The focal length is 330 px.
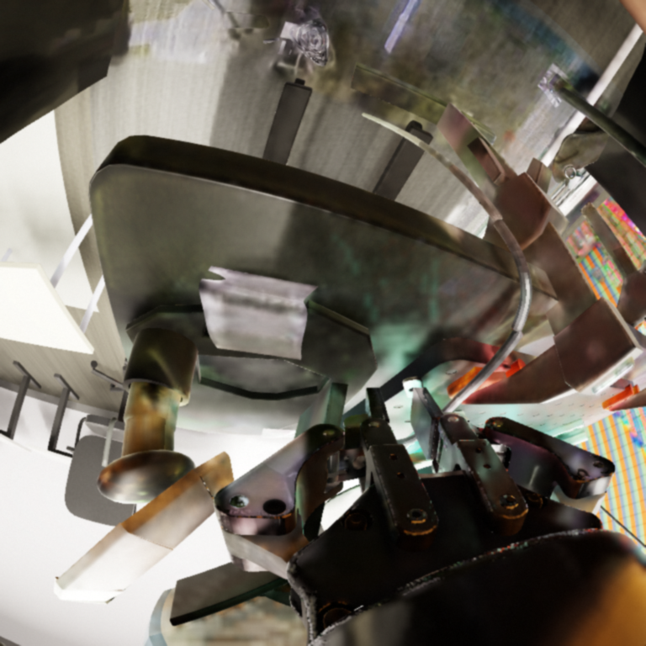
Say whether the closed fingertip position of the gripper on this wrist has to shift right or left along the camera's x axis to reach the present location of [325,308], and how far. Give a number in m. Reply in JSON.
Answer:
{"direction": "left", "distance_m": 0.037}

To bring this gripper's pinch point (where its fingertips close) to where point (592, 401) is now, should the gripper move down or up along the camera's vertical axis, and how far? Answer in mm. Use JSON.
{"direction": "down", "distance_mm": 30}

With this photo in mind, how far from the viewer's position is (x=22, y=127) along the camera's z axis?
14.71 inches

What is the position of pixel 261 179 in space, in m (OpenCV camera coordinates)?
(-0.018, -0.042, 0.089)

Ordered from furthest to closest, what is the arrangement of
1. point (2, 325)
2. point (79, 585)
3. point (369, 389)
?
1. point (2, 325)
2. point (369, 389)
3. point (79, 585)

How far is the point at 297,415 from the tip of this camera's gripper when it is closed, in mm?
83

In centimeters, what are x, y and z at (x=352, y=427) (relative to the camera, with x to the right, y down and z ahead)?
(1.2, 4.4, 13.2)

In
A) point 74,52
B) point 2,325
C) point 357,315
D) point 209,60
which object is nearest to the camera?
point 357,315

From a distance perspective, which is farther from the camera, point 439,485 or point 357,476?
point 357,476

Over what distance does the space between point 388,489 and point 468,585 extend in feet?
0.16

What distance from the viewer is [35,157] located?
0.75 m

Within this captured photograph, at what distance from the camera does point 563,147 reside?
0.71 meters

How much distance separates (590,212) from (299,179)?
398 millimetres

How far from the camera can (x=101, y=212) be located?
86mm

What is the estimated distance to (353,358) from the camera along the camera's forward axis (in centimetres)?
15.7

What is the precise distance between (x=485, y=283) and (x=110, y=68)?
3.493 ft

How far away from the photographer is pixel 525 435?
0.340ft

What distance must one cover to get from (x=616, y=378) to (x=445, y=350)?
0.08 m

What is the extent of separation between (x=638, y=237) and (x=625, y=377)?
819 mm

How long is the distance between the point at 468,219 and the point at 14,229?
1938 millimetres

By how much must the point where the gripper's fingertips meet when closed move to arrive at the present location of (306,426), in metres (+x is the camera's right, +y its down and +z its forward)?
(-0.048, 0.020, 0.030)

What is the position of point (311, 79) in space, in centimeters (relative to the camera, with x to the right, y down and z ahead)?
(-3.0, -64.0, 70.1)

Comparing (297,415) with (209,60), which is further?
(209,60)

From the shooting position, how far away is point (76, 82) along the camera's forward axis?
0.48 m

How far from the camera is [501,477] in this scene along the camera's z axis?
0.08 meters

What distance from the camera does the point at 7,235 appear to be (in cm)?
100.0

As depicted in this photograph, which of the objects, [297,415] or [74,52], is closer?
[297,415]
